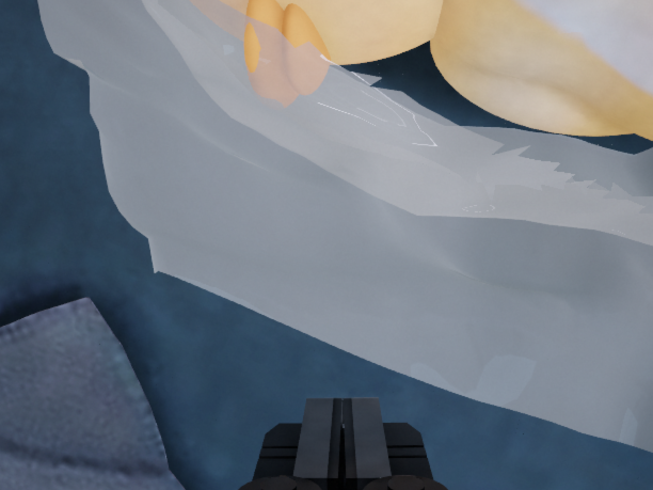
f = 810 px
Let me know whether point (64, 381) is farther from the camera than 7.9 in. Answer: Yep.
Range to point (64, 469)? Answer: About 11.0 in.
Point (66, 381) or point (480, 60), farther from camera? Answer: Point (66, 381).
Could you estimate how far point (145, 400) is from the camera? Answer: About 10.9 in.
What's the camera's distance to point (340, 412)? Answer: About 5.6 in.
